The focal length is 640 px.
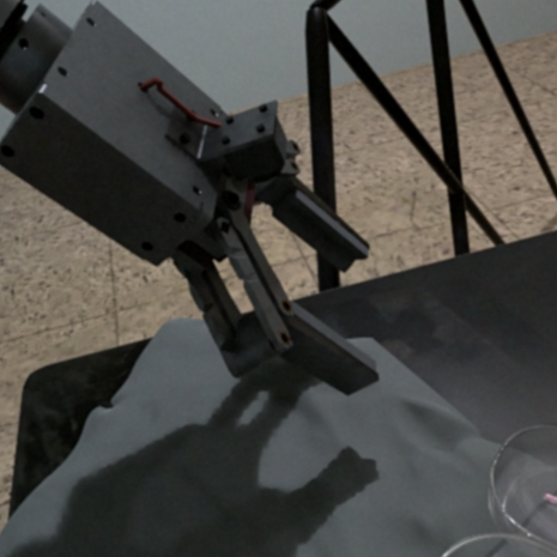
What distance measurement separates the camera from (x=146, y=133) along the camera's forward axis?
0.846 feet

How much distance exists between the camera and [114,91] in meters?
0.256

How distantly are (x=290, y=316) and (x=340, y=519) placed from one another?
0.107m

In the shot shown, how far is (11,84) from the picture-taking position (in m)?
0.244

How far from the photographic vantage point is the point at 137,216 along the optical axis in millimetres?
261

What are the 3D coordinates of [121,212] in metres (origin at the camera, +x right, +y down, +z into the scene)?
(-0.065, -0.027, 0.260)

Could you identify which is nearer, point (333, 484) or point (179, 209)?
point (179, 209)

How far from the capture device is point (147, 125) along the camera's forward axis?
0.262m

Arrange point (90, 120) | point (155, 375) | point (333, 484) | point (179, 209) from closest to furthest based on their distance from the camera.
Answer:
point (90, 120) → point (179, 209) → point (333, 484) → point (155, 375)

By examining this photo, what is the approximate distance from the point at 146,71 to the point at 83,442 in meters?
0.223

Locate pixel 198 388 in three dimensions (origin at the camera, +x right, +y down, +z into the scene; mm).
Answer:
(-51, 69, 393)

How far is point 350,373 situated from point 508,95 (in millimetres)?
1181

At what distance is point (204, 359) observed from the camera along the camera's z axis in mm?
414

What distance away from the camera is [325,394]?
1.224 feet

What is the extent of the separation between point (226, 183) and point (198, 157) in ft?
0.102

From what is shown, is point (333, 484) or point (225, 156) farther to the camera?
point (333, 484)

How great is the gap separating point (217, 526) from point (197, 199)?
0.168 metres

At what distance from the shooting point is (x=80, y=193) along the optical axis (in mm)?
254

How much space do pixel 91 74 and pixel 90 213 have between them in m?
0.054

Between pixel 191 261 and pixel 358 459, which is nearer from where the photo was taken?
pixel 191 261

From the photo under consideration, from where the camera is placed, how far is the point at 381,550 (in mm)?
297

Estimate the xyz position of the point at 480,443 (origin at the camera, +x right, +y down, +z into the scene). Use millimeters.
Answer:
(107, 88, 339)

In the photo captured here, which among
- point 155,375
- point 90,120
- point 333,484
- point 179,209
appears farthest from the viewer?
point 155,375
